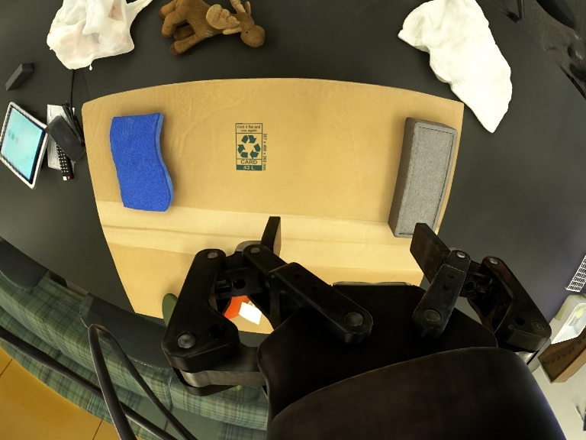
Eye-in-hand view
### What's the depth of the tablet seen at (x=22, y=135) in this frame? Reply in plain English.
453 millimeters.

### What's the depth of the white plastic bag seen at (x=73, y=37) in this frame? Reply in plain English.
312 millimeters.

### What's the depth of the spot at pixel (x=174, y=56) in this frame? Reply in plain English.
434 millimeters.

### What's the depth of the brown plush toy seen at (x=215, y=19) in this frame? Reply in plain English.
346 millimeters.

### What's the depth of the grey block seen at (x=421, y=163) in this frame? Reply in plain English.
233 millimeters.

### What's the depth of the blue sponge seen at (x=136, y=146) in this frame? Reply in plain English.
247 millimeters.

### Estimate the distance between the camera and the black remote control seen at (x=66, y=166). Reply in plain English.
The camera is 528 millimeters from the black remote control seen at (x=66, y=166).

